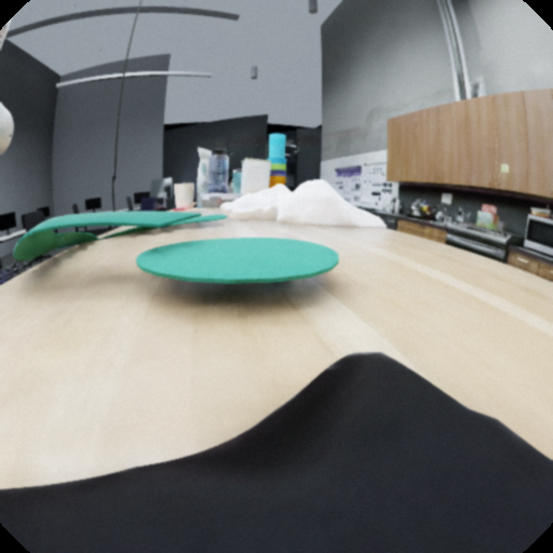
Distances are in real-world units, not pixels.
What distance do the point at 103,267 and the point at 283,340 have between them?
0.632 feet

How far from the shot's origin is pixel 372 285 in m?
0.167

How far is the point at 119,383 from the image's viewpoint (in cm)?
6.9

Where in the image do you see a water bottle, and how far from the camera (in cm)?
(221,167), 102.9 cm

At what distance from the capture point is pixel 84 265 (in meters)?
0.205

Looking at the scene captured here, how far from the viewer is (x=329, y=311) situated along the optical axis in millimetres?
129

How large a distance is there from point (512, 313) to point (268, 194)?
0.559 m

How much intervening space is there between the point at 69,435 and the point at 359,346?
0.107 meters

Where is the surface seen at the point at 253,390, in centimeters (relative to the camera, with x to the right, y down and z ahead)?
(-0.7, 3.5, 7.4)

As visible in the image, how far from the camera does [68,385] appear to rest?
0.062m

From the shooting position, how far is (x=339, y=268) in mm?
206

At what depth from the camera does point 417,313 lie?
12.4 centimetres

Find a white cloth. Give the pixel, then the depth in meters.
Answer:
(312, 204), 0.479 meters

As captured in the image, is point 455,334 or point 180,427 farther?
point 455,334

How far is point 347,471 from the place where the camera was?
0.115ft

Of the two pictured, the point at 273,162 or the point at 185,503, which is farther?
the point at 273,162

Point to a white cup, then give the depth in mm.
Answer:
(179, 189), 1046 mm

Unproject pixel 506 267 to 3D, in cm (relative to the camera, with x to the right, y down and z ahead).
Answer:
(29.9, -1.2, 23.7)

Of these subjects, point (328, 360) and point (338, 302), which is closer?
point (328, 360)

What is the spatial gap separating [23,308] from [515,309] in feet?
1.098
